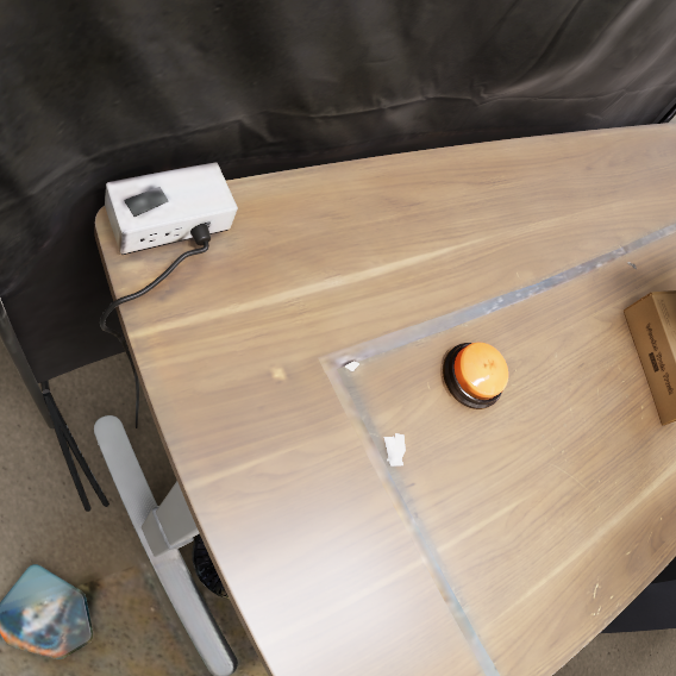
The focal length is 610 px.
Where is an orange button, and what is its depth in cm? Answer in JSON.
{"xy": [486, 373], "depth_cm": 72.7}
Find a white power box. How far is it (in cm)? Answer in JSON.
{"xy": [157, 208], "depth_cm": 63.9}
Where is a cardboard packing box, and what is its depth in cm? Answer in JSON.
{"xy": [657, 329], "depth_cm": 89.7}
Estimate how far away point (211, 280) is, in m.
0.680
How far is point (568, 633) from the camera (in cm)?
63.7
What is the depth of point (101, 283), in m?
0.830
